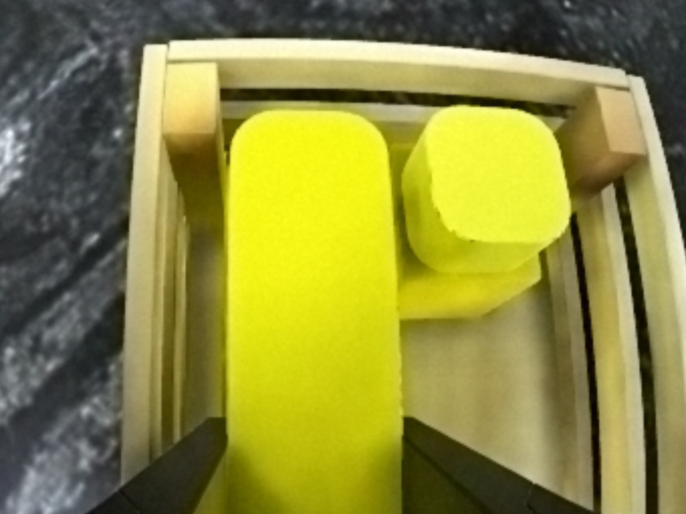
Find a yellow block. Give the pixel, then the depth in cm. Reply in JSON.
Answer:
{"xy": [307, 351], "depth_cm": 9.8}

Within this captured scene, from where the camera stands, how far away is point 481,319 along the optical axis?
166mm

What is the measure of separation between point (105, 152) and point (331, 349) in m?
0.108

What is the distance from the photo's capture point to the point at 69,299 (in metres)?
0.155

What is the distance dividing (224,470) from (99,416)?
7.7 centimetres

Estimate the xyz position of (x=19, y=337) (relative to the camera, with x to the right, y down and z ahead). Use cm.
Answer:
(-8.7, 2.1, 15.0)

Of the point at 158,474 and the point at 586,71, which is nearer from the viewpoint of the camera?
the point at 158,474

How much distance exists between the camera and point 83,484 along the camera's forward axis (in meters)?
0.141

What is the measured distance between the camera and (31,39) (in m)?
0.178

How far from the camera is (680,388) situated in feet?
0.362

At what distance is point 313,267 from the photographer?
102mm

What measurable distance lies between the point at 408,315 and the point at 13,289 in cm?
10.8

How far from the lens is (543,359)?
0.541 ft

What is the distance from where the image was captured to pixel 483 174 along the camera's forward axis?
0.112 m

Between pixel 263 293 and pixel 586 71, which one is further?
pixel 586 71

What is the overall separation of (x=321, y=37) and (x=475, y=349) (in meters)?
0.107

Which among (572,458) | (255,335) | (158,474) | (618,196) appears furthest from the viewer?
(618,196)

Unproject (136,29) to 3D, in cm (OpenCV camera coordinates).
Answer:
(-6.5, -7.5, 18.4)
